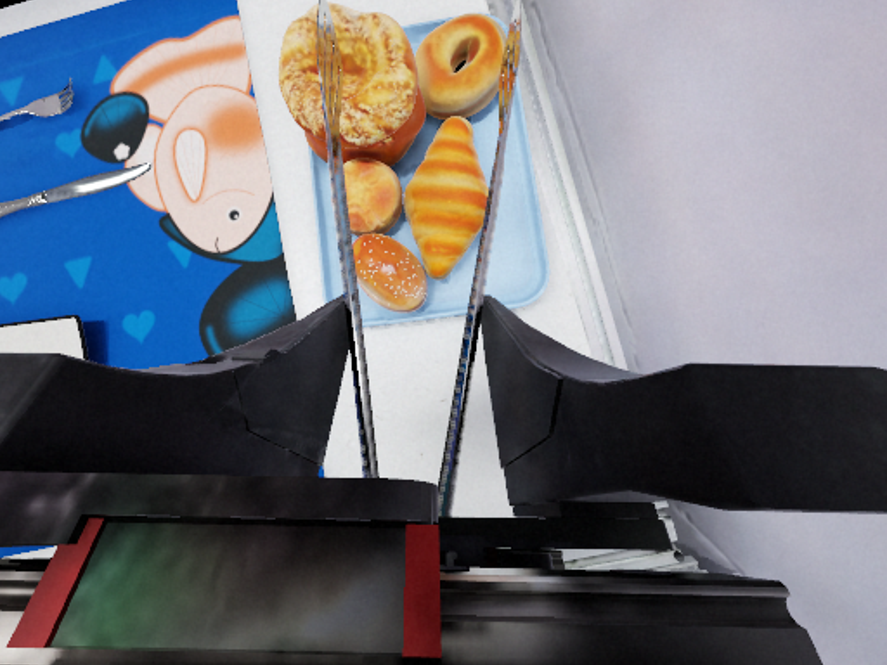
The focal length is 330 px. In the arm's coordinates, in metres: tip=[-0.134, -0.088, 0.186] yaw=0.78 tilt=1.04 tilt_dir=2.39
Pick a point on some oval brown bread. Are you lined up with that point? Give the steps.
Oval brown bread: pixel (381, 255)
Where the gripper would land if lowered straight down: (432, 313)
Offset right in the image ≈ -0.043 m
Offset up in the image ≈ 0.050 m
Image right, in the arm's axes = (cos(yaw), sin(yaw)) = (cos(0.78), sin(0.78)) = (0.711, 0.703)
Image up, in the arm's axes = (-sin(yaw), cos(yaw)) = (-0.703, 0.711)
Move = offset right · image right + offset up · image up = -0.043 · (0.711, 0.703) + 0.050 · (-0.703, 0.711) = (-0.066, 0.005) m
Target = tip + move = (-0.134, -0.088) + (-0.066, 0.005) = (-0.200, -0.083) m
Length of the move = √((-0.066)² + 0.005²) = 0.066 m
Lined up (within 0.02 m)? 0.066 ≥ 0.02, so no
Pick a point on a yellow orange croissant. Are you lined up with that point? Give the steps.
Yellow orange croissant: pixel (435, 198)
Where the gripper would land if lowered straight down: (432, 313)
Offset right in the image ≈ 0.004 m
Offset up in the image ≈ 0.100 m
Image right, in the arm's axes = (cos(yaw), sin(yaw)) = (cos(0.78), sin(0.78)) = (0.711, 0.703)
Image up, in the arm's axes = (-sin(yaw), cos(yaw)) = (-0.703, 0.711)
Move = offset right · image right + offset up · image up = 0.004 · (0.711, 0.703) + 0.100 · (-0.703, 0.711) = (-0.067, 0.074) m
Target = tip + move = (-0.134, -0.088) + (-0.067, 0.074) = (-0.201, -0.014) m
Length of the move = √((-0.067)² + 0.074²) = 0.100 m
Lined up (within 0.02 m)? 0.100 ≥ 0.02, so no
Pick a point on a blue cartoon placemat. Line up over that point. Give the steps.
Blue cartoon placemat: pixel (207, 217)
Where the gripper would land if lowered straight down: (432, 313)
Offset right in the image ≈ -0.244 m
Offset up in the image ≈ 0.102 m
Image right, in the arm's axes = (cos(yaw), sin(yaw)) = (cos(0.78), sin(0.78)) = (0.711, 0.703)
Image up, in the arm's axes = (-sin(yaw), cos(yaw)) = (-0.703, 0.711)
Move = offset right · image right + offset up · image up = -0.244 · (0.711, 0.703) + 0.102 · (-0.703, 0.711) = (-0.245, -0.099) m
Target = tip + move = (-0.134, -0.088) + (-0.245, -0.099) = (-0.379, -0.187) m
Length of the move = √((-0.245)² + (-0.099)²) = 0.264 m
Lined up before moving (within 0.02 m)? 0.264 ≥ 0.02, so no
